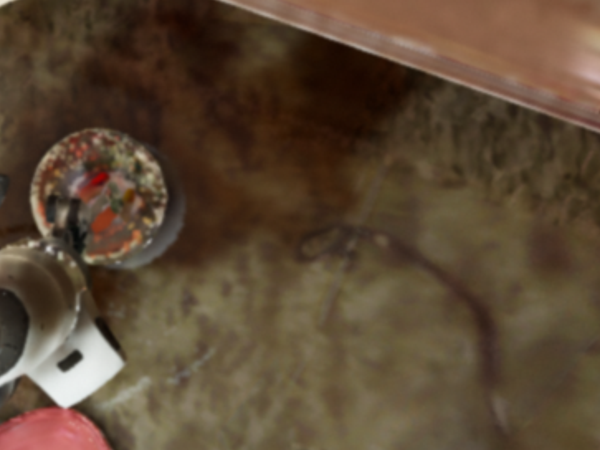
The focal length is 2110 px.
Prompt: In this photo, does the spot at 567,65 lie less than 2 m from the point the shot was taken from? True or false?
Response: True.

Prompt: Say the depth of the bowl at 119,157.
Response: Somewhere near 1.92 m.

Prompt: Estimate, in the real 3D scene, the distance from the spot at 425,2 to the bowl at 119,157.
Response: Around 0.88 m.

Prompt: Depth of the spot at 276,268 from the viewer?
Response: That's 1.92 m.

